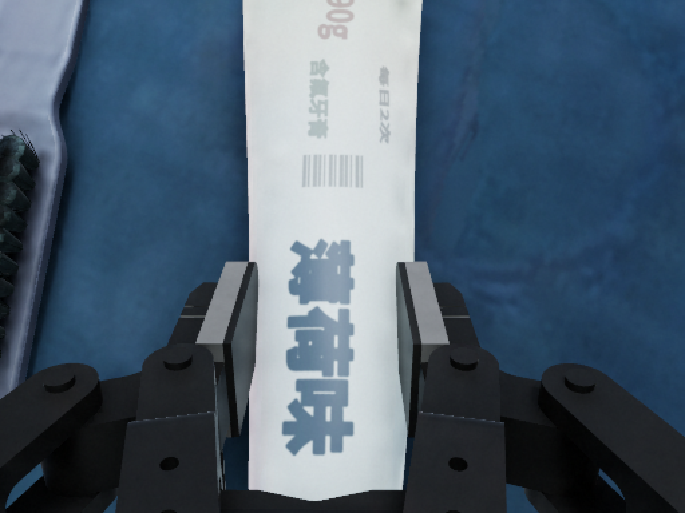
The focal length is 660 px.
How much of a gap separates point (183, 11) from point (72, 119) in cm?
4.8

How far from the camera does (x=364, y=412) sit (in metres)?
0.143

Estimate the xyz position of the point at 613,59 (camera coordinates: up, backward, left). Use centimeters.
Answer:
(6.2, -20.7, -8.4)

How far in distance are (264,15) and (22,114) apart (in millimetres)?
74

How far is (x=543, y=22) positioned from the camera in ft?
0.685

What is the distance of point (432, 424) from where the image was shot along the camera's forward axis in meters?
0.092

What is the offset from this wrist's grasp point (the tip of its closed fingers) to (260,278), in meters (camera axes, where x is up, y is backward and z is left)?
(0.007, -0.005, 0.016)

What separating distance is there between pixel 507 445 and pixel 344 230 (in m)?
0.066

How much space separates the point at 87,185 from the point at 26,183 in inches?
0.82

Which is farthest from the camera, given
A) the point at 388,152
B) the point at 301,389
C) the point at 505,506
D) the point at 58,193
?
the point at 58,193

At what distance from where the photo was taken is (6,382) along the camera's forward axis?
178mm

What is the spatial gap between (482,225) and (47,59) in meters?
0.138

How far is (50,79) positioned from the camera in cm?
19.3

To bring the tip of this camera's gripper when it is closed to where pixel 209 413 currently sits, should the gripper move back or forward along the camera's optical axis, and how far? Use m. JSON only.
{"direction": "back", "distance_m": 0.058}

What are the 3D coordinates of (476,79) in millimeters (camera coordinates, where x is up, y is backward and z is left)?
(55, -205, -42)

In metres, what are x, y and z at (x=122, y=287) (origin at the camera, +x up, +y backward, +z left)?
(-0.009, -0.191, 0.063)

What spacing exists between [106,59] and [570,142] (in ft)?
0.474

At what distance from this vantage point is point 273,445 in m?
0.142

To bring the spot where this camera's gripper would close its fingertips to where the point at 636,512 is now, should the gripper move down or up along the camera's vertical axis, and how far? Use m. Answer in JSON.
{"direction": "down", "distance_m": 0.023}

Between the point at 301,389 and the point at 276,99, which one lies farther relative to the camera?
the point at 276,99

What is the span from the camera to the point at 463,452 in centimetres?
8.7

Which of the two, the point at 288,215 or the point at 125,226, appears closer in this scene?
the point at 288,215

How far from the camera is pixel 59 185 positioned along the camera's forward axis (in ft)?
0.617

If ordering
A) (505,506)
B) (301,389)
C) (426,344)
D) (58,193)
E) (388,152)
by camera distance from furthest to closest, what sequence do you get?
(58,193), (388,152), (301,389), (426,344), (505,506)

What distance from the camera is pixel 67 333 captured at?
0.618 feet

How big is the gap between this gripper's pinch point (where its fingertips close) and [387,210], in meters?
0.029
